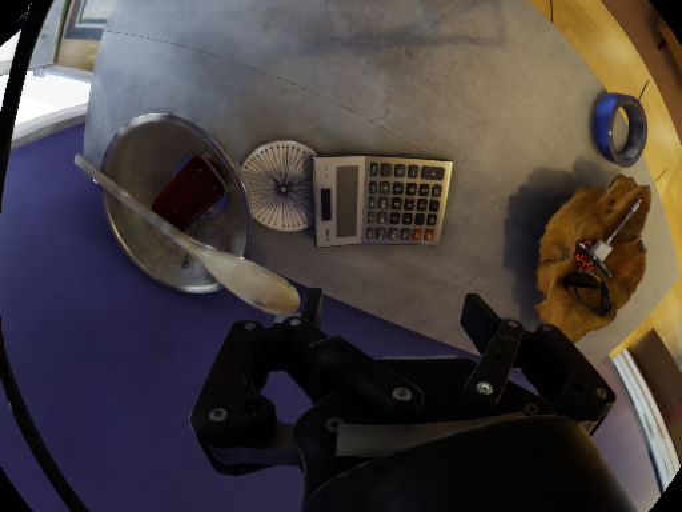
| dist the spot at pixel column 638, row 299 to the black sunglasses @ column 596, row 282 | 30.7 centimetres |
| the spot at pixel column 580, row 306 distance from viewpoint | 33.8 centimetres |
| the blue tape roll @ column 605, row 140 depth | 19.8 centimetres |
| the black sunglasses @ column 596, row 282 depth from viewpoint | 27.9 centimetres |
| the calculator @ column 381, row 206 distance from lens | 28.0 centimetres |
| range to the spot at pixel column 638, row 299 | 35.0 centimetres |
